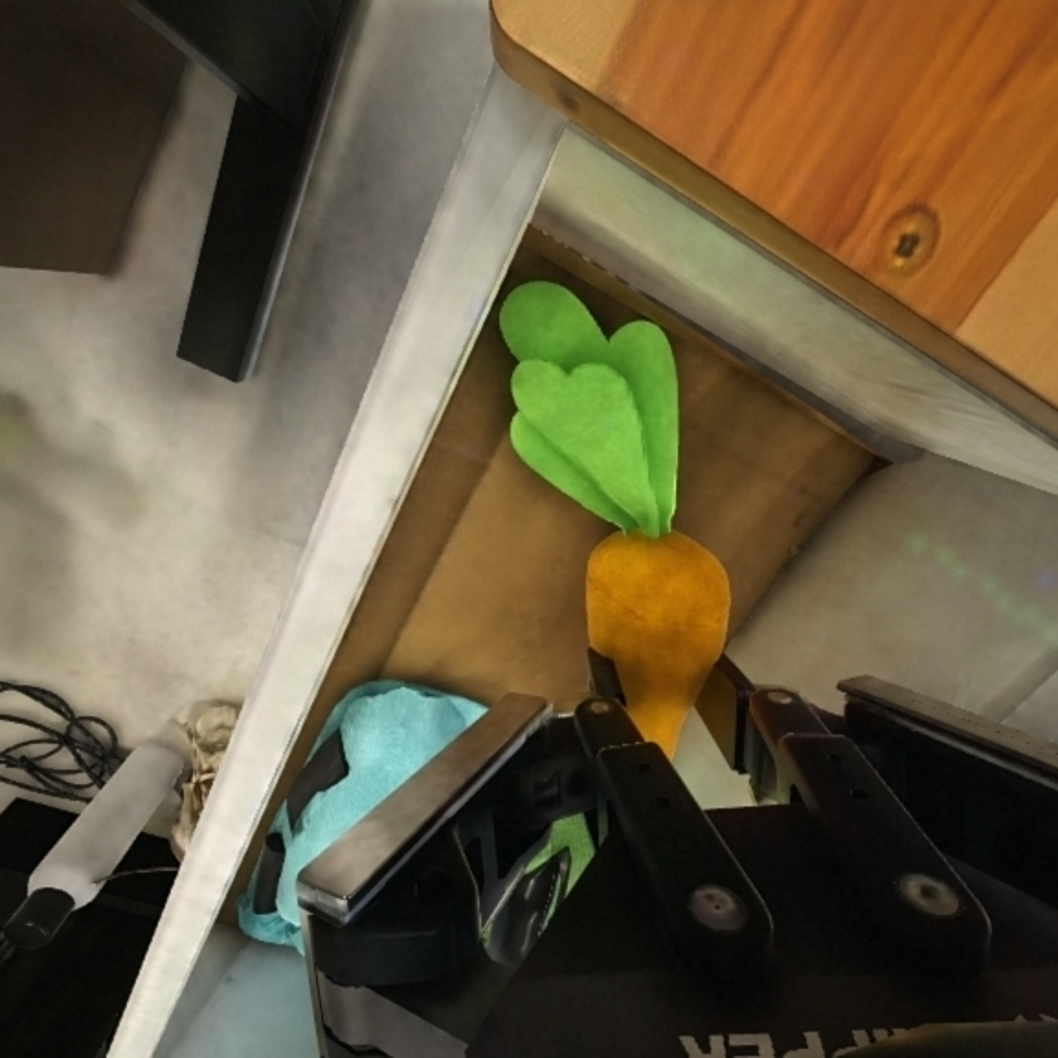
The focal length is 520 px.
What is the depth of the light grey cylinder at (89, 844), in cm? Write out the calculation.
True span ≈ 7.6 cm
Edges: (70, 828), (115, 866)
Apparent span = √((115 - 70)² + (866 - 828)²) = 59 px
Distance from the camera = focal length × true span / apparent span = 520 × 7.6 / 59 = 67.0 cm
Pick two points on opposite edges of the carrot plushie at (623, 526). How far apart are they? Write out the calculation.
True span ≈ 13.8 cm
Edges: (565, 288), (676, 741)
Apparent span = √((676 - 565)² + (741 - 288)²) = 466 px
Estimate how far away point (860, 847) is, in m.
0.07
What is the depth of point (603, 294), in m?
0.14
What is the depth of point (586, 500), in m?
0.15
